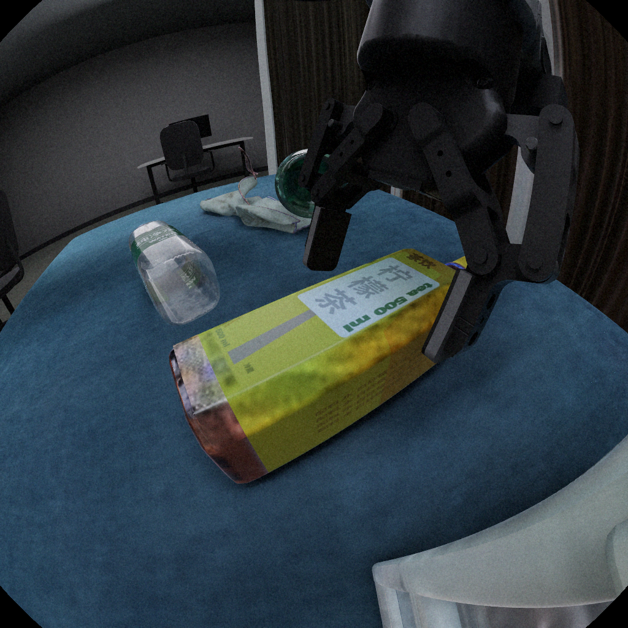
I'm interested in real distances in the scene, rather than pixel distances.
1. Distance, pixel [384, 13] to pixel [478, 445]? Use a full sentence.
As the crow flies, pixel [384, 13] to pixel [478, 445] is 20.6 cm.
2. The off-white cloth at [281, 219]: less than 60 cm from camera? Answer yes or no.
Yes
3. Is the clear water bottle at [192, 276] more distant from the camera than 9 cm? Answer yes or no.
Yes
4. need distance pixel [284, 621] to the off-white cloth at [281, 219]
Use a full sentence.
The Euclidean distance from pixel [284, 621] to the off-white cloth at [281, 219] measures 38.2 cm.
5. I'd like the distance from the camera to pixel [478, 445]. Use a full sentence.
Measured from the camera, pixel [478, 445] is 12.4 cm away.
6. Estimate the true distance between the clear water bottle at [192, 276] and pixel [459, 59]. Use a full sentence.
The distance separating the clear water bottle at [192, 276] and pixel [459, 59] is roughly 21.1 cm.
